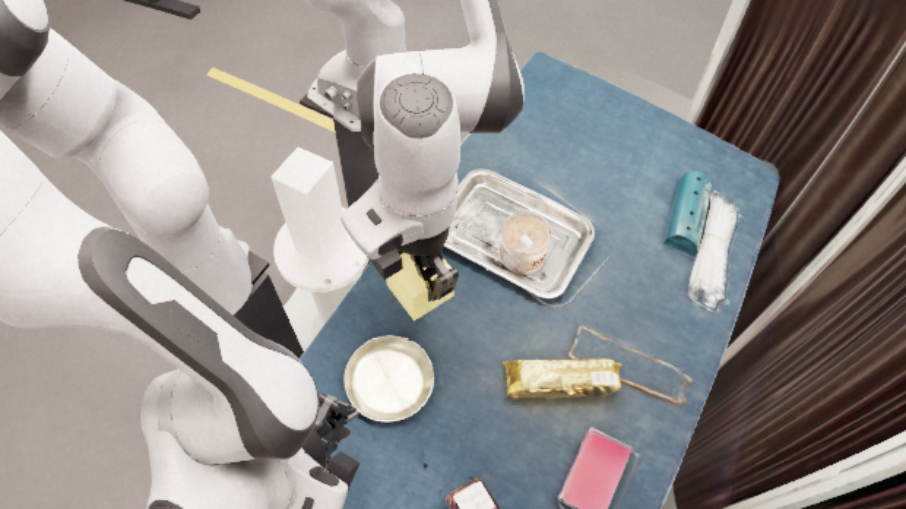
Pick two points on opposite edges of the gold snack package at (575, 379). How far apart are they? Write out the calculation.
Actual size ≈ 17.0 cm
Edge pixels: (507, 379), (619, 379)
Size in pixels = 619 - 507 = 112 px
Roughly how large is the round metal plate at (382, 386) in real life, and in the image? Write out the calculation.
Actual size ≈ 13.5 cm
Edge pixels: (343, 378), (433, 378)
Size in pixels = 433 - 343 = 90 px
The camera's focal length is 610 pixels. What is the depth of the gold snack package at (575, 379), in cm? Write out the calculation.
Distance = focal length * actual size / size in pixels = 610 * 17.0 / 112 = 92.6 cm
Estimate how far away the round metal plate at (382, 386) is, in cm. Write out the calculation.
Distance = focal length * actual size / size in pixels = 610 * 13.5 / 90 = 91.5 cm
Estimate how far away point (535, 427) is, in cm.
88.1
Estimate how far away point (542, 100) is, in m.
1.19
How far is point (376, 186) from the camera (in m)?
0.67
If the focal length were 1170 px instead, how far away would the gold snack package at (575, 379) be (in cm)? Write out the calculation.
Distance = focal length * actual size / size in pixels = 1170 * 17.0 / 112 = 177.6 cm
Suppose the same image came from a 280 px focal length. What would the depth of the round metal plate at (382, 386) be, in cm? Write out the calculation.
Distance = focal length * actual size / size in pixels = 280 * 13.5 / 90 = 42.0 cm
